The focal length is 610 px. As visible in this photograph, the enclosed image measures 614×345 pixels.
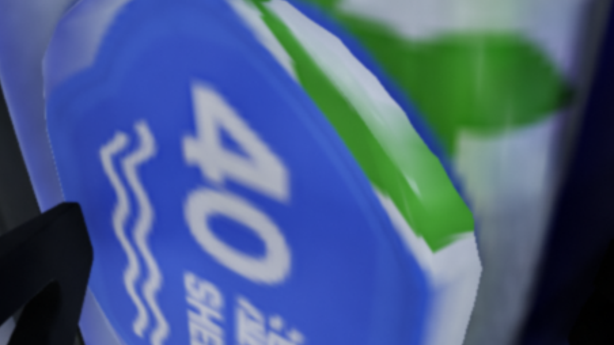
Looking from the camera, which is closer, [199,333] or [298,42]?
[298,42]

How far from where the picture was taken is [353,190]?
0.074 meters

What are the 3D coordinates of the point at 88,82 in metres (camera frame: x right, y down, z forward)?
(-0.034, -0.014, 0.095)

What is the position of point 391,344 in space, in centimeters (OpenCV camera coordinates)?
(1.2, 2.4, 8.5)

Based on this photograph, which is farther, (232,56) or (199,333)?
(199,333)

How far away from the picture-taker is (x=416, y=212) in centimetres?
7.1

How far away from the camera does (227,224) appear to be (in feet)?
0.310

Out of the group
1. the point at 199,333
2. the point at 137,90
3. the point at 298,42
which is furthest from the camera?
the point at 199,333

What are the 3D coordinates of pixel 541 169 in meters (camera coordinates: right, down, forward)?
(0.028, 0.000, 0.073)

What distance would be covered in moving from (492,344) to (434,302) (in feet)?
0.067

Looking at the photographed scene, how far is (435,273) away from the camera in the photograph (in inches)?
2.98

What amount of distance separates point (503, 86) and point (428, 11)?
0.039ft

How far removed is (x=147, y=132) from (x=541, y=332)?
2.78 inches

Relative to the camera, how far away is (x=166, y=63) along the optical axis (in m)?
0.083

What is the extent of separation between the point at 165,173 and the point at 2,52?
4.2 cm

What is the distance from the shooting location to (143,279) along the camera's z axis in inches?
4.73

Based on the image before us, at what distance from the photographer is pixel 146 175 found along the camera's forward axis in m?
0.100

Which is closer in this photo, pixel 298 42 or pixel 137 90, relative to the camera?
pixel 298 42

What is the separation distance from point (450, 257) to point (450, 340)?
0.69 inches

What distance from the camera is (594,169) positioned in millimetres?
79

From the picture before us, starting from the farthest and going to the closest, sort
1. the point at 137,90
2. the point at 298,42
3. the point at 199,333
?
the point at 199,333
the point at 137,90
the point at 298,42

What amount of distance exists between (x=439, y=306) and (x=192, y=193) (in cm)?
4.1

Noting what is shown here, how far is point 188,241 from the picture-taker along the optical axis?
0.103 metres
